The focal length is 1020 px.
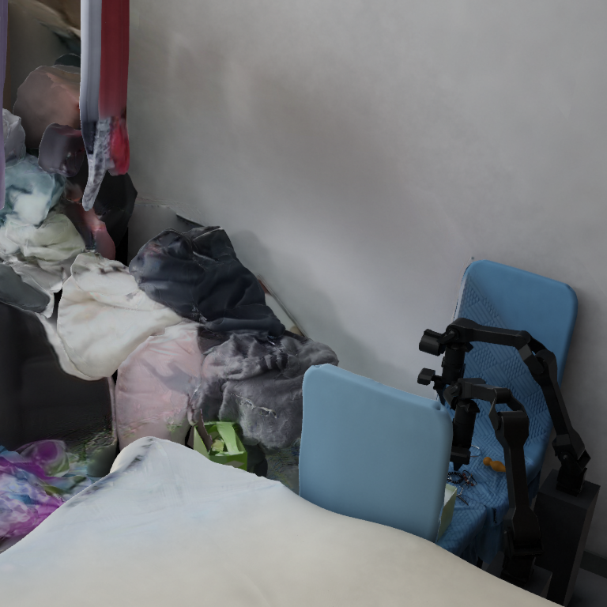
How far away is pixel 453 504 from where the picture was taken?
2.620 meters

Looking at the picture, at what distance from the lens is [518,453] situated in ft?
8.135

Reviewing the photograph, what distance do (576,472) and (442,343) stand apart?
50.3 cm

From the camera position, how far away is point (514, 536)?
2422 mm

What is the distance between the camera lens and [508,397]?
2552 mm

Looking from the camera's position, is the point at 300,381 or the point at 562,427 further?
the point at 300,381

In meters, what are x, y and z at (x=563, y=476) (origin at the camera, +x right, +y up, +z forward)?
(0.722, -0.481, 2.832)

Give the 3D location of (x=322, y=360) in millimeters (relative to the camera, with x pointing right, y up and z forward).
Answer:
(59, -173, 3122)

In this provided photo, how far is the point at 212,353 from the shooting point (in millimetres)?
3123

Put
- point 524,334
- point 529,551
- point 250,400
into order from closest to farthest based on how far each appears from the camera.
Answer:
point 529,551 → point 524,334 → point 250,400

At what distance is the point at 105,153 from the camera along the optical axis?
9.579 feet

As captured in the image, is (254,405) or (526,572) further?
(254,405)

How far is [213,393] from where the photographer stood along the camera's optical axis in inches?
122.59

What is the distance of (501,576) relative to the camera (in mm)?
2473

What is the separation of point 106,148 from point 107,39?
1.002 ft

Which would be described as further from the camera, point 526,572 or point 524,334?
point 524,334

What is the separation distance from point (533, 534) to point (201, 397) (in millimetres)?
1133

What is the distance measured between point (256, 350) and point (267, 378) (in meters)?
0.097

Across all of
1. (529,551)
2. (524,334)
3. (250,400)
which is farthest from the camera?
(250,400)

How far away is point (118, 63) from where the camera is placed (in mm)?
2839

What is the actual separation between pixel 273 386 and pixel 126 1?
1180 mm

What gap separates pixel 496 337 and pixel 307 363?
60.8cm

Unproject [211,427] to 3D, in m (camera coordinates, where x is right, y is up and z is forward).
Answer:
(-0.280, -0.376, 3.105)
